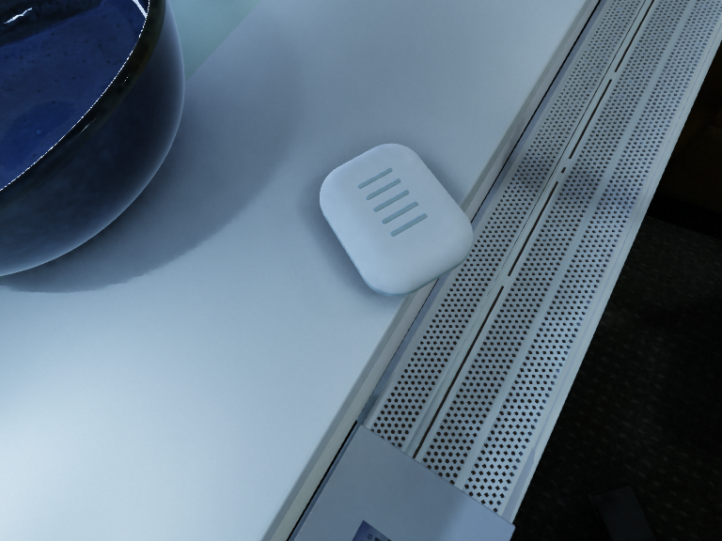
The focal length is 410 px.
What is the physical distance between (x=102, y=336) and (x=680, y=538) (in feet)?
3.239

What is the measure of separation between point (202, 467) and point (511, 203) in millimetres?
312

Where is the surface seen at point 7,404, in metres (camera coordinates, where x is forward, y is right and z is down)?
(0.162, -0.141, 0.053)

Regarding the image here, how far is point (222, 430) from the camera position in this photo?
148mm

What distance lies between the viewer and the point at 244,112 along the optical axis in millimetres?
206

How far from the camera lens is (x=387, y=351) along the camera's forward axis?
0.285 meters

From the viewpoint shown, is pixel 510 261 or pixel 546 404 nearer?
pixel 546 404

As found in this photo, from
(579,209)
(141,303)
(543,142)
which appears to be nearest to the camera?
(141,303)

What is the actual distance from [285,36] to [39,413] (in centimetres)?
21.4

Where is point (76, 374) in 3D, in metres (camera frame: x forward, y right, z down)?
(0.163, -0.114, 0.042)

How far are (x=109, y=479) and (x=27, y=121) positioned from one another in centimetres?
18.7

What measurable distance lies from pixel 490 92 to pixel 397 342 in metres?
0.181

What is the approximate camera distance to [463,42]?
0.206 metres

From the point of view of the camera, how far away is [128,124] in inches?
5.59

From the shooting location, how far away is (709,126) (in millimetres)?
695

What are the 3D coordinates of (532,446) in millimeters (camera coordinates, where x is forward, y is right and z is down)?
(282, 119, 122)

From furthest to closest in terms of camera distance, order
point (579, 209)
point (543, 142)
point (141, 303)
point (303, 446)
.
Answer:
1. point (543, 142)
2. point (579, 209)
3. point (141, 303)
4. point (303, 446)

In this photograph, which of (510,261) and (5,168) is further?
(510,261)

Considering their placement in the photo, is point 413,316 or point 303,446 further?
point 413,316

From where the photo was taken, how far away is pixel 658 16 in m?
0.416

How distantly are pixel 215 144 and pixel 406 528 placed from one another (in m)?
0.265

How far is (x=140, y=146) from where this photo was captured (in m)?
0.154

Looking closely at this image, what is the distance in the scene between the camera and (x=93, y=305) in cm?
17.4
